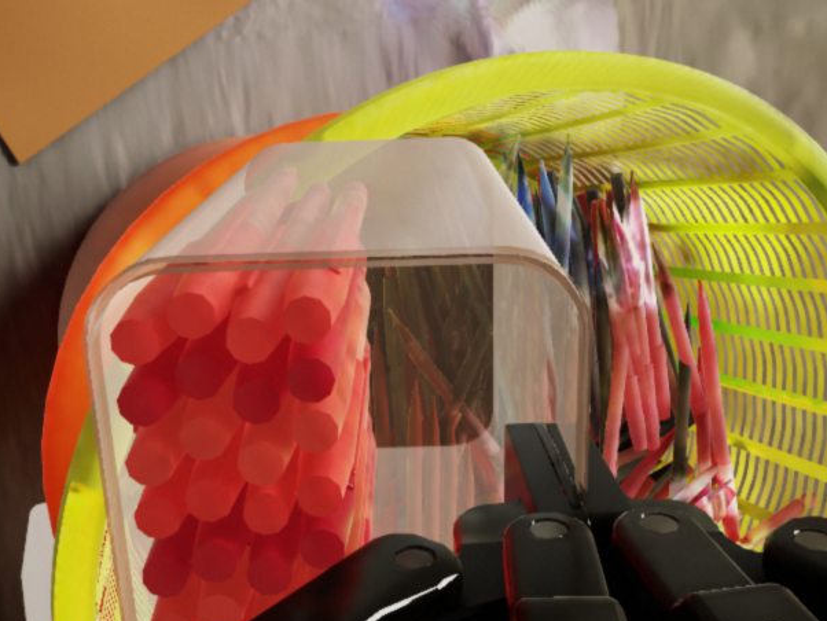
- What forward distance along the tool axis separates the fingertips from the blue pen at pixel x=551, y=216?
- 31.1 cm.
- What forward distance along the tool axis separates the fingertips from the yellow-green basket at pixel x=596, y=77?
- 20.5 cm.
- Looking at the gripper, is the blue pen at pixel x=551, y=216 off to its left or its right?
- Right.
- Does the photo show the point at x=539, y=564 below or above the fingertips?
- Below.
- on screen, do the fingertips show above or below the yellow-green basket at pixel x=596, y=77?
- Below.
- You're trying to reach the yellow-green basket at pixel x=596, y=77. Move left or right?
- Right.
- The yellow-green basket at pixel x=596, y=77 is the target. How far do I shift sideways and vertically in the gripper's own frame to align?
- Right 5.4 cm, then up 6.3 cm.
